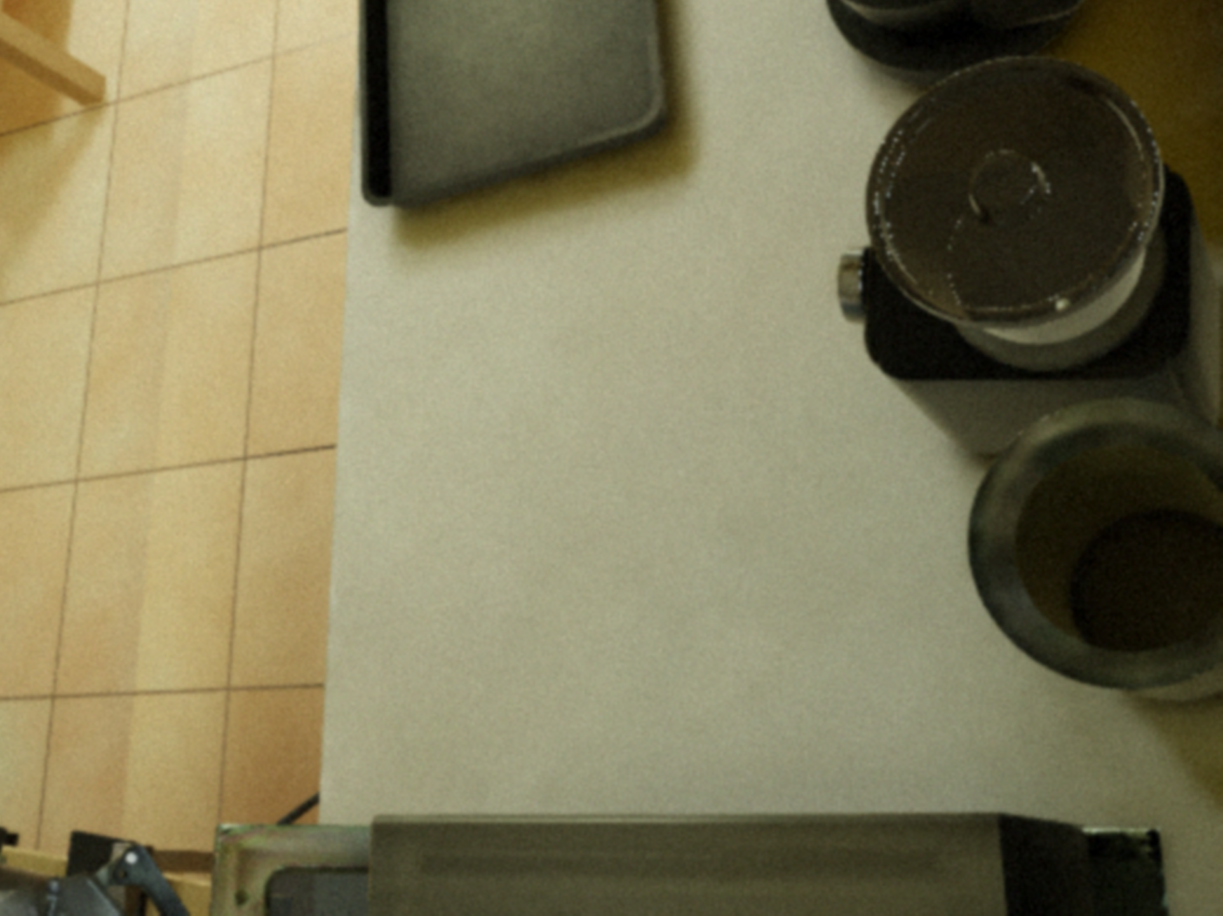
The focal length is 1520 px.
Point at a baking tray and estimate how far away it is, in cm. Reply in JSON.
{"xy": [519, 38], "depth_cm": 115.9}
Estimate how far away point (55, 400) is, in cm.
264.9
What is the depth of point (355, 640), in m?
1.080
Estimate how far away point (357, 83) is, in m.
1.233
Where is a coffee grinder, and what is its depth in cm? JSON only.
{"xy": [1083, 297], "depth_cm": 62.5}
